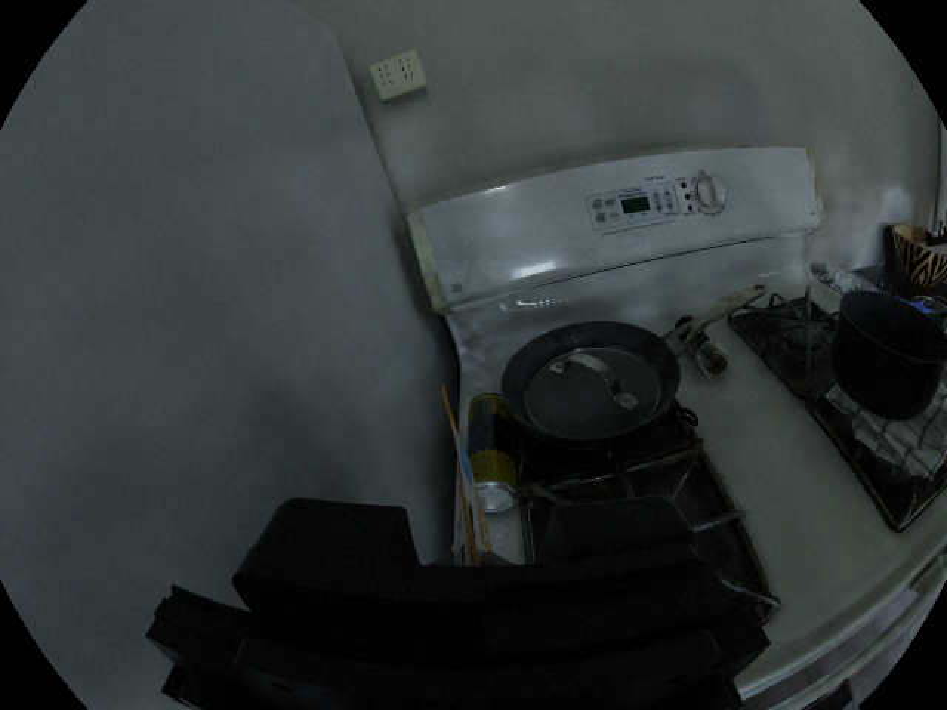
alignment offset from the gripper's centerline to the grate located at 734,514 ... 238 mm to the right / 82 mm down.
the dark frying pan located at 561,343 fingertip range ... 374 mm.
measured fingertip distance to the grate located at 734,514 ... 262 mm.
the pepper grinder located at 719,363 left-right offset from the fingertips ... 334 mm to the right.
